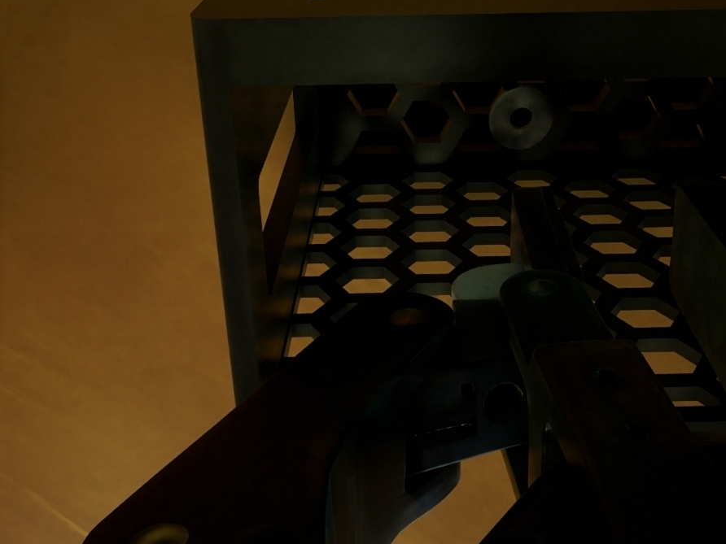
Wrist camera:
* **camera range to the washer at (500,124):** 28.2 cm
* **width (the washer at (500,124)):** 1.9 cm
